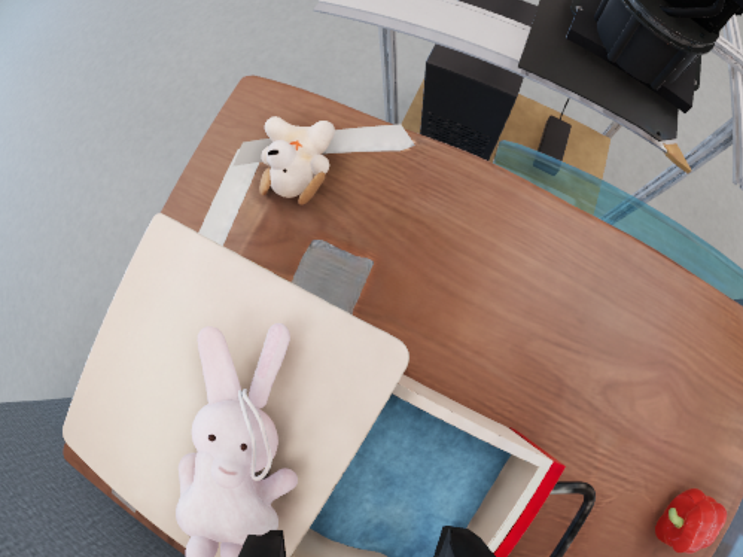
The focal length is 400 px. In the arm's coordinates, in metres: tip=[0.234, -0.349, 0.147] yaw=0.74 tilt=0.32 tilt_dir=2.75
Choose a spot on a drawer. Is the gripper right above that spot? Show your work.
Drawer: at (511, 501)
Going straight down, the gripper lands at: (377, 464)
Gap right in the image ≈ 0.072 m
Gap up in the image ≈ -0.013 m
Image right, in the arm's axes = (cos(yaw), sin(yaw)) = (cos(0.74), sin(0.74)) = (0.738, 0.674)
Image up, in the arm's axes = (-sin(yaw), cos(yaw)) = (-0.674, 0.738)
Move = gap right × image right + gap up × image up = 0.072 × (0.738, 0.674) + (-0.013) × (-0.674, 0.738) = (0.062, 0.039) m
Target = tip + move = (0.234, -0.349) + (0.062, 0.039) = (0.296, -0.310) m
Distance to move = √(0.062² + 0.039²) = 0.073 m
Lined up (within 0.02 m)? 0.073 ≥ 0.02, so no
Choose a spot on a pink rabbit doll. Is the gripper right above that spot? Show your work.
Pink rabbit doll: at (224, 450)
Going straight down, the gripper lands at: (377, 464)
Gap right in the image ≈ -0.057 m
Gap up in the image ≈ 0.029 m
Image right, in the arm's axes = (cos(yaw), sin(yaw)) = (cos(0.74), sin(0.74)) = (0.738, 0.674)
Image up, in the arm's axes = (-sin(yaw), cos(yaw)) = (-0.674, 0.738)
Move = gap right × image right + gap up × image up = -0.057 × (0.738, 0.674) + 0.029 × (-0.674, 0.738) = (-0.062, -0.017) m
Target = tip + move = (0.234, -0.349) + (-0.062, -0.017) = (0.172, -0.366) m
Distance to move = √((-0.062)² + (-0.017)²) = 0.064 m
Lined up (within 0.02 m)? 0.064 ≥ 0.02, so no
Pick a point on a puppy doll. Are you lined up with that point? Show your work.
Puppy doll: at (289, 180)
Going straight down, the gripper lands at: (377, 464)
Gap right in the image ≈ -0.059 m
Gap up in the image ≈ 0.185 m
Image right, in the arm's axes = (cos(yaw), sin(yaw)) = (cos(0.74), sin(0.74)) = (0.738, 0.674)
Image up, in the arm's axes = (-sin(yaw), cos(yaw)) = (-0.674, 0.738)
Move = gap right × image right + gap up × image up = -0.059 × (0.738, 0.674) + 0.185 × (-0.674, 0.738) = (-0.168, 0.097) m
Target = tip + move = (0.234, -0.349) + (-0.168, 0.097) = (0.066, -0.252) m
Distance to move = √((-0.168)² + 0.097²) = 0.194 m
Lined up (within 0.02 m)? 0.194 ≥ 0.02, so no
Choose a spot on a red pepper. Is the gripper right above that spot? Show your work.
Red pepper: at (702, 519)
Going straight down, the gripper lands at: (377, 464)
Gap right in the image ≈ 0.248 m
Gap up in the image ≈ -0.077 m
Image right, in the arm's axes = (cos(yaw), sin(yaw)) = (cos(0.74), sin(0.74)) = (0.738, 0.674)
Image up, in the arm's axes = (-sin(yaw), cos(yaw)) = (-0.674, 0.738)
Move = gap right × image right + gap up × image up = 0.248 × (0.738, 0.674) + (-0.077) × (-0.674, 0.738) = (0.235, 0.110) m
Target = tip + move = (0.234, -0.349) + (0.235, 0.110) = (0.469, -0.239) m
Distance to move = √(0.235² + 0.110²) = 0.259 m
Lined up (within 0.02 m)? 0.259 ≥ 0.02, so no
